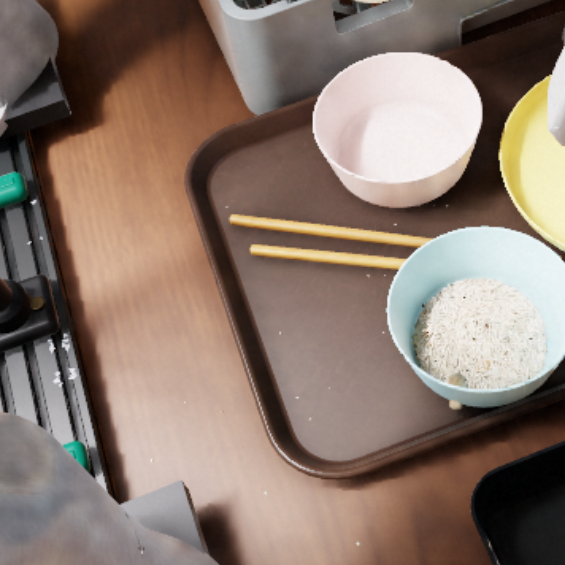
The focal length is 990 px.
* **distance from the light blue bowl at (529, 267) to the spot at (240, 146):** 24.9 centimeters
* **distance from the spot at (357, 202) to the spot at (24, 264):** 24.0 centimeters
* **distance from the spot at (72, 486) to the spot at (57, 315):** 34.6 centimeters
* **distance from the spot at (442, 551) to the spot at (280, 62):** 36.9 centimeters
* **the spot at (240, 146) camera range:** 76.6 centimeters
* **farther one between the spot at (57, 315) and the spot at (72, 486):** The spot at (57, 315)
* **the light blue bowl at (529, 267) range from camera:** 63.8 centimeters
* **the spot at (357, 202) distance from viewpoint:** 72.0 centimeters
